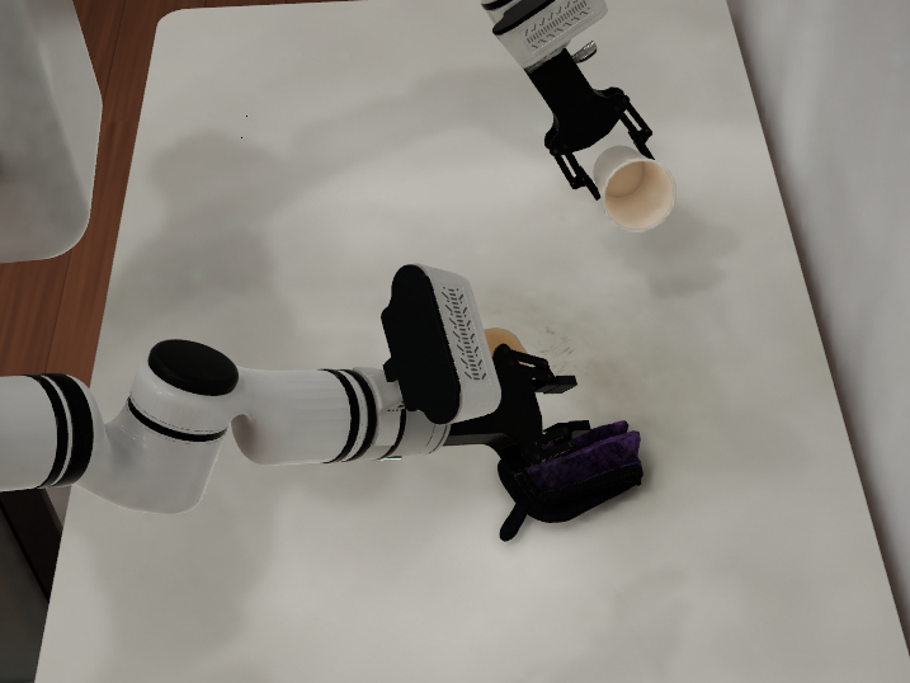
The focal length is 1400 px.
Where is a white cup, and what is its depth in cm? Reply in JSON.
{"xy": [631, 205], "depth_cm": 137.2}
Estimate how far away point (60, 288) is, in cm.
247.0
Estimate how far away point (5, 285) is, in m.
2.48
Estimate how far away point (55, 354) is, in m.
2.37
